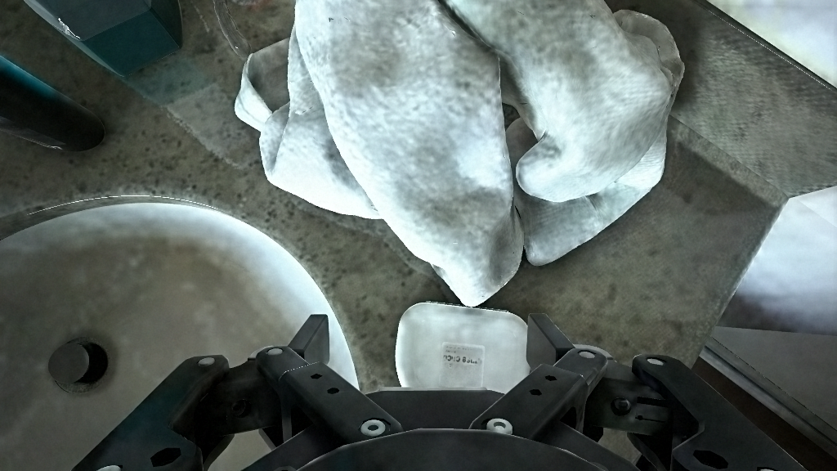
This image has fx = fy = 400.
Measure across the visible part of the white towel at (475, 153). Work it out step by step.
True span ≈ 22.9 cm
Edges: (260, 153), (665, 153)
Span in pixels = 665 - 260 = 405 px
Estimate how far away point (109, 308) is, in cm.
39.1
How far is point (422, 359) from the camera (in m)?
0.232
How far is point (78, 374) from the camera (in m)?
0.379
